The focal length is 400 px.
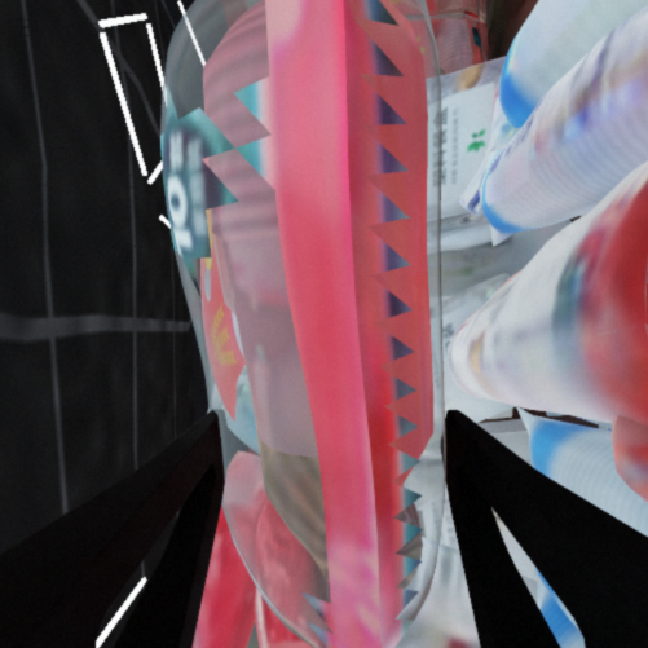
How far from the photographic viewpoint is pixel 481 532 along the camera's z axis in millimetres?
90

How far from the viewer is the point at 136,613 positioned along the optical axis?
0.265 feet

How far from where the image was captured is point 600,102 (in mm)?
169

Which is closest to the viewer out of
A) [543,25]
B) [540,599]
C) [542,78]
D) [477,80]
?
[543,25]

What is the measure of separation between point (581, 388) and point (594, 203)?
0.129m

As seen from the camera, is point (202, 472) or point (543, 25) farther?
point (543, 25)

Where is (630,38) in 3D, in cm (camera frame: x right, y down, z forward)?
(11.5, -10.6, 15.7)

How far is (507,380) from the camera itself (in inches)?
7.70

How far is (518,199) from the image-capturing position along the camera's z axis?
25.1cm

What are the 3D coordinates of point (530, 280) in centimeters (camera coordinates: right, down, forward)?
(9.2, -1.9, 17.9)

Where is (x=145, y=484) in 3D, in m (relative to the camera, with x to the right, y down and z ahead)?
(-0.032, 0.029, 0.070)

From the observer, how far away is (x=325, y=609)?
89 millimetres

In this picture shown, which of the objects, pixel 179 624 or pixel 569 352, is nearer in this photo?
pixel 179 624

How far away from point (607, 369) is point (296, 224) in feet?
0.353

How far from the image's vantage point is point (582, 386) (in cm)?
13.4

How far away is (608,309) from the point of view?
0.378 feet

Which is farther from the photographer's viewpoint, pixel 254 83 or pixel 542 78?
pixel 542 78

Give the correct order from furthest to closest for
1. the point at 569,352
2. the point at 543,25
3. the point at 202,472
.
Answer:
the point at 543,25 → the point at 569,352 → the point at 202,472

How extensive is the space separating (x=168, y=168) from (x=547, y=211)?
23.6 cm

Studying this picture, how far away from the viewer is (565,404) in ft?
0.512

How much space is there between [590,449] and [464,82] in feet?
1.244

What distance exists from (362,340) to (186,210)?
0.132ft

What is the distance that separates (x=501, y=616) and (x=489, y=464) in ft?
0.108
